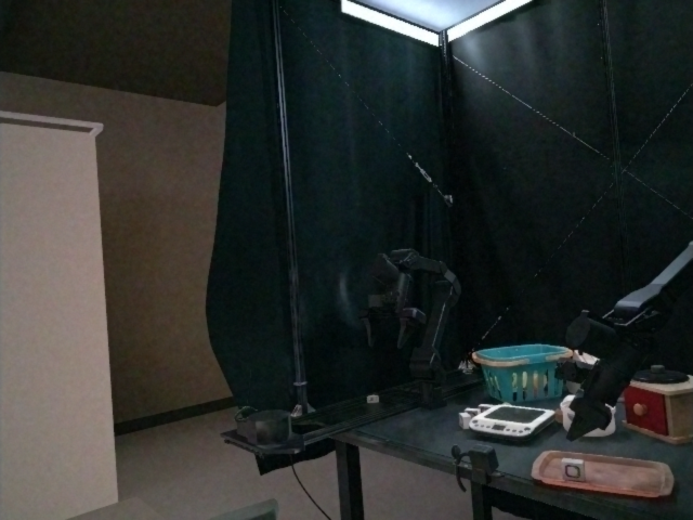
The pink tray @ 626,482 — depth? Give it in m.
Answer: 0.90
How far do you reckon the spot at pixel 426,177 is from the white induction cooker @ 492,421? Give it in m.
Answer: 0.96
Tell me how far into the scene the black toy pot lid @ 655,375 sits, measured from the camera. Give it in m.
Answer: 1.15
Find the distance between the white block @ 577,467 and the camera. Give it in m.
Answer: 0.92
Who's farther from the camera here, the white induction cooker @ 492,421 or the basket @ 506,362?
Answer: basket
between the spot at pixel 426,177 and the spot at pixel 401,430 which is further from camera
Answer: spot at pixel 426,177
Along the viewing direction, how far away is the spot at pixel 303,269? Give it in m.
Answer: 1.51
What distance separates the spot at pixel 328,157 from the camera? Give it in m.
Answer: 1.60
